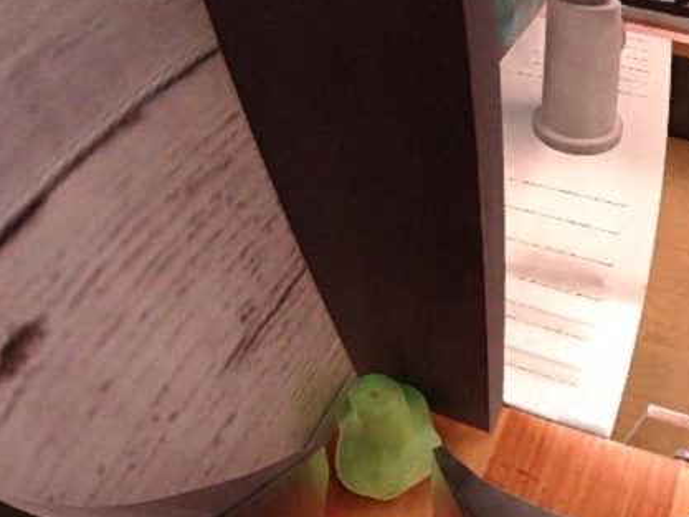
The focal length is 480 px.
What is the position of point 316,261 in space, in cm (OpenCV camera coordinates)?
(-0.7, 0.1, 11.2)

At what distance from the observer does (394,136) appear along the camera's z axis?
6.9cm

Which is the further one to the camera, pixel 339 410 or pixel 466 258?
pixel 339 410

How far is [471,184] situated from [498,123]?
0.035 ft

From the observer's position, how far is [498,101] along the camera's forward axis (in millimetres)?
66

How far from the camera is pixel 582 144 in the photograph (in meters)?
0.21

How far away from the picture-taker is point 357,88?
0.07 metres

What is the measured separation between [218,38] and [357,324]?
0.08 m

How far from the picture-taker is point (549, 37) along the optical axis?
0.19 metres

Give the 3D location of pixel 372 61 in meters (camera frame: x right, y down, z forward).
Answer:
(0.003, -0.027, 0.061)

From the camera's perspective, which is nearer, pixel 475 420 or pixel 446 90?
pixel 446 90

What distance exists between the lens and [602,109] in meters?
0.20

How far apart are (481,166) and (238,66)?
44 mm

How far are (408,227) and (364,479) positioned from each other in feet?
0.25

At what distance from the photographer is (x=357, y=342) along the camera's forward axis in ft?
0.44

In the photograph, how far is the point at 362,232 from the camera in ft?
0.30

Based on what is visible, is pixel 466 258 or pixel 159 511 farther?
pixel 466 258
